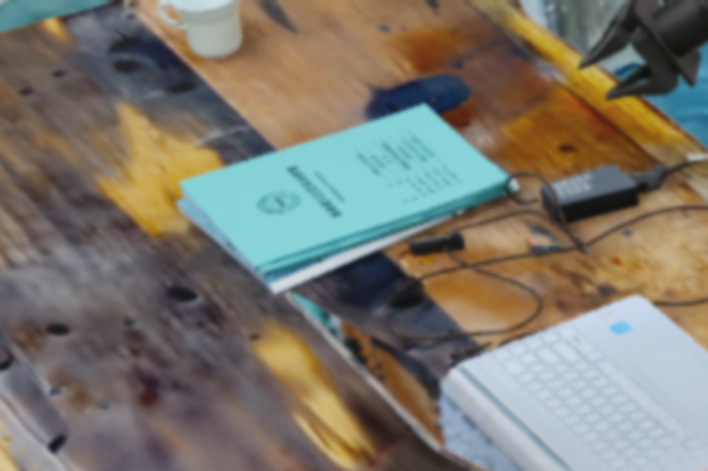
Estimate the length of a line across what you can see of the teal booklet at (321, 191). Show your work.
Actual span: about 29.4 cm
Endpoints: (215, 227), (468, 142)
Apparent span = sqrt((468 - 215)^2 + (227 - 142)^2) = 267 px
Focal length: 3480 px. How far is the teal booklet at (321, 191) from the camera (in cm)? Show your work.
Depth = focal length * actual span / apparent span = 3480 * 29.4 / 267 = 383.2 cm
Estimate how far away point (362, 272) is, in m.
3.631
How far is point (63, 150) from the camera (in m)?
3.860
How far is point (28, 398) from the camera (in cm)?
343.2
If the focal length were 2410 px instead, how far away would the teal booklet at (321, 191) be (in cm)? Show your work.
Depth = focal length * actual span / apparent span = 2410 * 29.4 / 267 = 265.4 cm
